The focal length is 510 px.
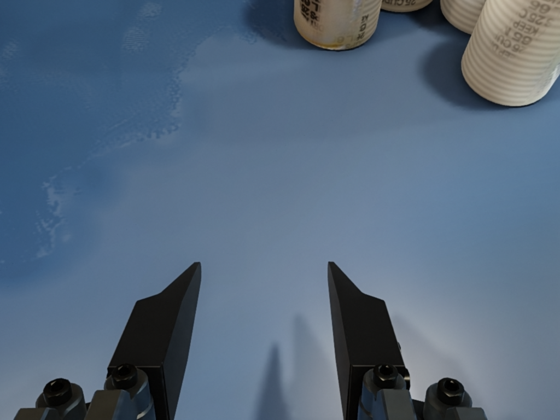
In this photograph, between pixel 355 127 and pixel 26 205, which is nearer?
pixel 26 205

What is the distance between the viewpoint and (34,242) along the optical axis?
10.26 inches

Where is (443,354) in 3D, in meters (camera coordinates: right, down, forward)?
(0.076, 0.067, 0.235)

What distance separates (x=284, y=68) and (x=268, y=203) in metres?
0.10

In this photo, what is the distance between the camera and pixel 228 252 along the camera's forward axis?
25.9cm

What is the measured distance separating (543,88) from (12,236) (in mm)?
304

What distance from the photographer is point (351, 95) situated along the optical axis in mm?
307

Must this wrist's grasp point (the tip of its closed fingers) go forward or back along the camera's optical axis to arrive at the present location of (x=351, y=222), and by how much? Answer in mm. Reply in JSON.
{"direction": "forward", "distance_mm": 94}

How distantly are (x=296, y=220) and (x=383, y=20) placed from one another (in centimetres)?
16.0

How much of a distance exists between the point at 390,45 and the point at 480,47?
2.37 inches

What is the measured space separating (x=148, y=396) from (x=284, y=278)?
14.6 centimetres

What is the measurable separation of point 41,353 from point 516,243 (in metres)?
0.24

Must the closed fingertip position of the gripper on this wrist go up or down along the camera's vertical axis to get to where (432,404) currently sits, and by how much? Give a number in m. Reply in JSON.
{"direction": "down", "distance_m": 0.020}

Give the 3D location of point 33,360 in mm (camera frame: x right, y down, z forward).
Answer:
(-114, 69, 233)

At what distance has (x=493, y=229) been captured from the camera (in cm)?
26.6

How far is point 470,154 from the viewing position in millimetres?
287

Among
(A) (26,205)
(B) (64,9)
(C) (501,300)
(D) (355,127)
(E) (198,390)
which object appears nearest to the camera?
(E) (198,390)

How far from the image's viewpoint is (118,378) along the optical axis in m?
0.11

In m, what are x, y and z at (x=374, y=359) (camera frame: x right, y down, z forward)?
(0.022, 0.034, 0.117)

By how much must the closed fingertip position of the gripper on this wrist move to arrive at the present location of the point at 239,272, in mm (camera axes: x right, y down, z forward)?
(-15, 12, 80)

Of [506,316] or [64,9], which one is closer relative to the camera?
[506,316]

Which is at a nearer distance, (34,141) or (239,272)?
(239,272)

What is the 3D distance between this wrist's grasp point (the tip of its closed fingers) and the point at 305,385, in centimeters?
8.3

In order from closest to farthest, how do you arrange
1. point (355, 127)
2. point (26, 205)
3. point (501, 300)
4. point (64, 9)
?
point (501, 300) → point (26, 205) → point (355, 127) → point (64, 9)

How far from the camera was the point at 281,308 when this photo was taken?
0.24m

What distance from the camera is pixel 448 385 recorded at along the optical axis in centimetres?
10.5

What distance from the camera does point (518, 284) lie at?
0.25 m
